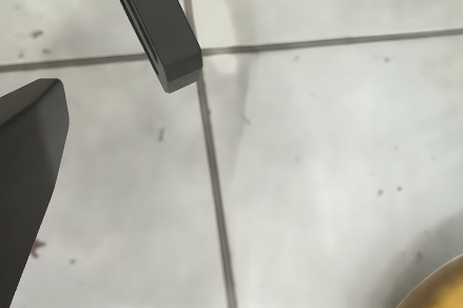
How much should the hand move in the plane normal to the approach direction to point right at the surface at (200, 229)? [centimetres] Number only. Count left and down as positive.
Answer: (3.0, 16.5)
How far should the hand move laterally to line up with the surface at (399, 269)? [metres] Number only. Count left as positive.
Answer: -0.086
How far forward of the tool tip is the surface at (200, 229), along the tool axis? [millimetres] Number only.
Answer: 144
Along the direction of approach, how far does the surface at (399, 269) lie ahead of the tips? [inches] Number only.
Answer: 5.8
